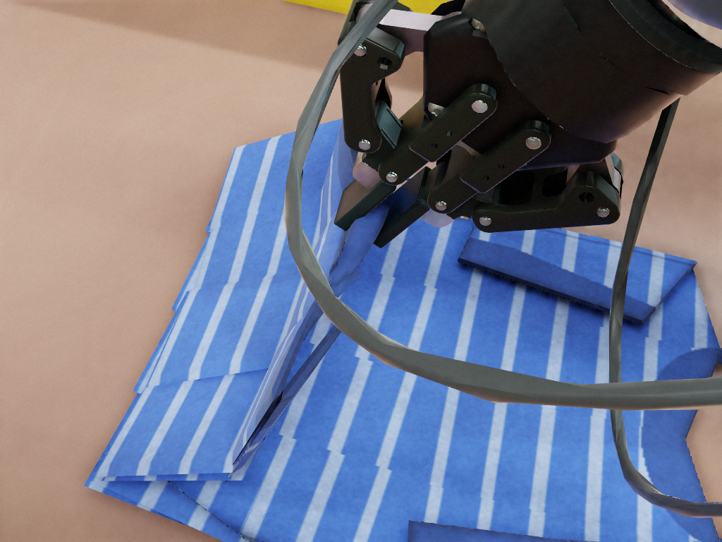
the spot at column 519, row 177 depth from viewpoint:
42.5 centimeters.
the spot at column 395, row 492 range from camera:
51.4 centimeters.
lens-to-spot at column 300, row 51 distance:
71.5 centimeters.
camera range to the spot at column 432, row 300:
58.8 centimeters.
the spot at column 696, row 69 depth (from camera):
31.1 centimeters.
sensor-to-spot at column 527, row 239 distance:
61.5 centimeters.
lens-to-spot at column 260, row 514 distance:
50.1 centimeters.
